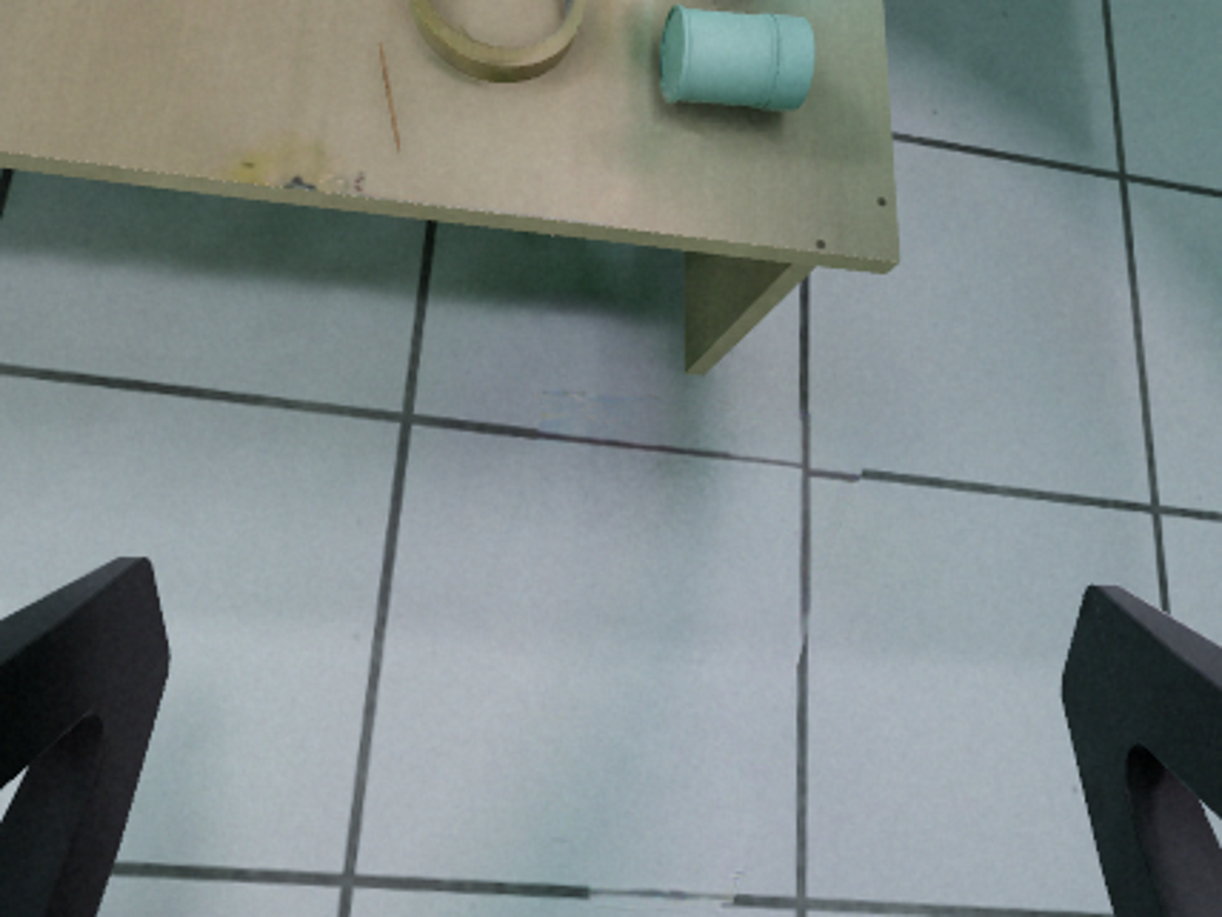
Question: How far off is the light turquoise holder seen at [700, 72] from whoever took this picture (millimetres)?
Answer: ~579 millimetres

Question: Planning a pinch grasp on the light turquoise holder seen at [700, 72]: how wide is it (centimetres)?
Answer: ~4.4 centimetres

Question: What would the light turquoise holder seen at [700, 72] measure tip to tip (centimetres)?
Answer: ~8.1 centimetres

